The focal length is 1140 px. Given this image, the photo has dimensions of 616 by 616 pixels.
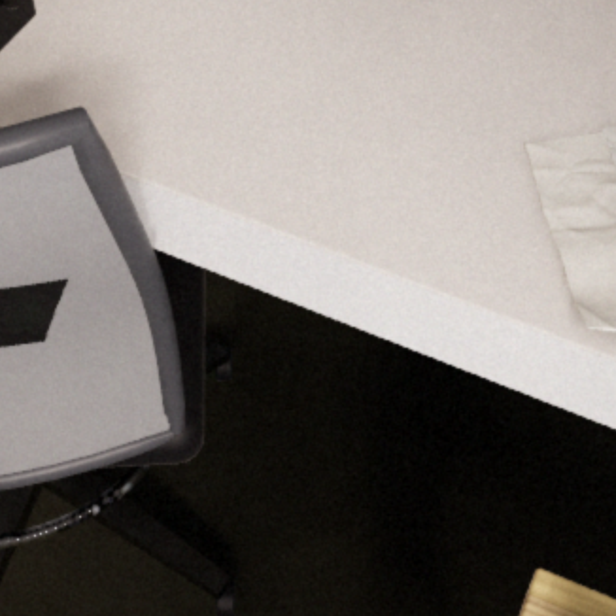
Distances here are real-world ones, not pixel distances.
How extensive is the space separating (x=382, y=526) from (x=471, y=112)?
35.01 inches

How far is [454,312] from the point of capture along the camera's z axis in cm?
73.6

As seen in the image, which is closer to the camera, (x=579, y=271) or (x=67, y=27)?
(x=579, y=271)

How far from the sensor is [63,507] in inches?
63.21

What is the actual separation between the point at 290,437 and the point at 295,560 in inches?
7.24

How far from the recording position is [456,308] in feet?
2.401

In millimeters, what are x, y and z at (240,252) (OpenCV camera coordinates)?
(-46, -39, 791)

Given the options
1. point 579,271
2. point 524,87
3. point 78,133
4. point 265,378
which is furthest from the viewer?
point 265,378

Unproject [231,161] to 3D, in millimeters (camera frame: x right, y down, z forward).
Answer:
(-53, -101, 788)

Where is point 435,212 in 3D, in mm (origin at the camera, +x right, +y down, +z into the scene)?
(86, -64, 764)

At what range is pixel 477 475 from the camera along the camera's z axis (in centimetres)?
163.8

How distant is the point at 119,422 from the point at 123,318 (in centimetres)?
16.4

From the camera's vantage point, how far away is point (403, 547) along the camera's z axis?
1576 millimetres

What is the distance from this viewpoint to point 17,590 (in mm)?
1539

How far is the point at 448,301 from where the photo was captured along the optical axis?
0.729 meters

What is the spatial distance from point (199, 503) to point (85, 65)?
889mm

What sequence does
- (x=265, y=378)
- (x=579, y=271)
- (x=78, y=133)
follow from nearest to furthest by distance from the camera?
(x=78, y=133)
(x=579, y=271)
(x=265, y=378)

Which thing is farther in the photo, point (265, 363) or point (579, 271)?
point (265, 363)

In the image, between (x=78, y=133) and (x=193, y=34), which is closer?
(x=78, y=133)

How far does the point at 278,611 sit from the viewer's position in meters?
1.525

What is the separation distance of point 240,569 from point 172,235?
84.3 cm

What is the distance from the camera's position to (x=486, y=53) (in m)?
0.858

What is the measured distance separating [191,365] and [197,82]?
35.6 centimetres
